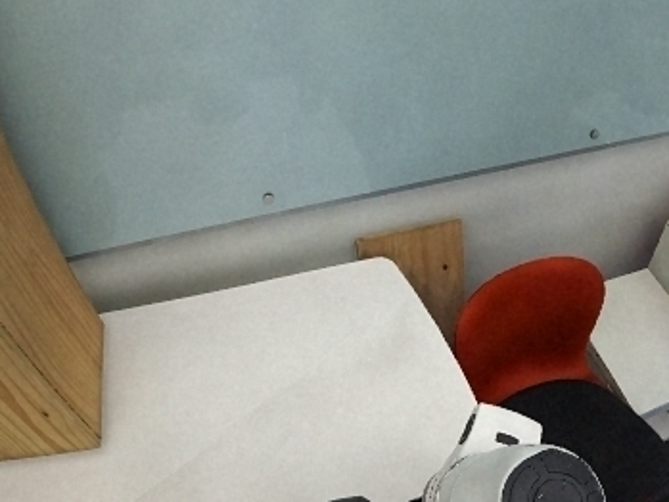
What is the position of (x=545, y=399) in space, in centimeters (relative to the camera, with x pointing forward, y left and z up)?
(121.8, -50.0, -37.1)

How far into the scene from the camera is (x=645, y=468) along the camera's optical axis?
3.408 feet

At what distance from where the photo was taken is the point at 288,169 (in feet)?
3.401

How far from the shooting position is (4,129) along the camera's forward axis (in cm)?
83.7

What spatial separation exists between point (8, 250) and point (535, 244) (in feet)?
4.107

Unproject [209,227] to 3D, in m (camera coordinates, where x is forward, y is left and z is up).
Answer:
(1.111, 0.259, 0.047)

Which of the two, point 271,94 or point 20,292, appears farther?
point 271,94

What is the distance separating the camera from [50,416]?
2.688ft

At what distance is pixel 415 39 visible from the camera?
2.952ft

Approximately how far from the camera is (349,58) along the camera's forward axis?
2.959 ft

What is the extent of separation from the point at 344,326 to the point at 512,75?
1.978ft

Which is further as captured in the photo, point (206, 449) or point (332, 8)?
point (206, 449)

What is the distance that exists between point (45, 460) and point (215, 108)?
739 mm

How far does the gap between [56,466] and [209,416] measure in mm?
324

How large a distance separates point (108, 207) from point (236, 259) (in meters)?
0.319

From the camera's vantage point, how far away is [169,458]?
0.898m

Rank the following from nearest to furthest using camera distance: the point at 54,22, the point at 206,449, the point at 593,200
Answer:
1. the point at 54,22
2. the point at 206,449
3. the point at 593,200

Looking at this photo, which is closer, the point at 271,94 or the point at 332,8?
the point at 332,8

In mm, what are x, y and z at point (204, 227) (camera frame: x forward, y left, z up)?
(1086, 266, 45)

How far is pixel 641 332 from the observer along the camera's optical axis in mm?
1337

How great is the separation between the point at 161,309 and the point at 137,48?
567 millimetres

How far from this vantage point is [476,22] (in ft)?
2.942

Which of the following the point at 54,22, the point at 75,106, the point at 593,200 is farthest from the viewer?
the point at 593,200
